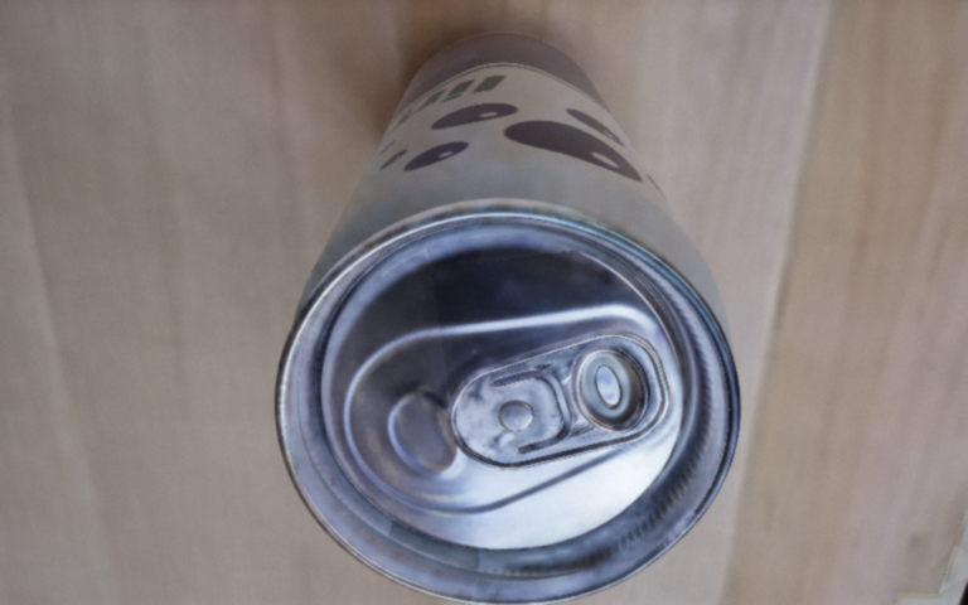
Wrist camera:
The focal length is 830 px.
Q: Point x=884, y=323 — left of the gripper or not?
Options: No | Yes
A: No
Q: Point x=914, y=530 — left of the gripper or not?
Options: Yes | No
A: No
Q: Point x=27, y=269 — left of the gripper or not?
Options: No | Yes
A: Yes
Q: how far in front of the tool tip is point x=884, y=323, along the approach
Options: 5.7 inches | 2.9 inches | 1.4 inches
A: 5.7 inches
Q: wrist cam: point x=914, y=530 above or below the jaws' center line, how far
Options: up: 5.0 inches | down: 5.0 inches
A: down: 5.0 inches
